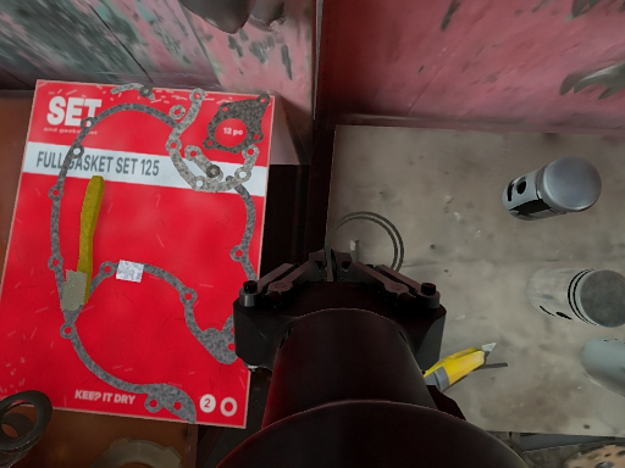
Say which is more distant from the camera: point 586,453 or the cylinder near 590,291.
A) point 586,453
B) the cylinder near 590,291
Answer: A
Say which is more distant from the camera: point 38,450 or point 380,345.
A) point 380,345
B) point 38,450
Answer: B
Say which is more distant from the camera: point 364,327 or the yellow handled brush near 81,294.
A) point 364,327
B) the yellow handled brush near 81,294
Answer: B
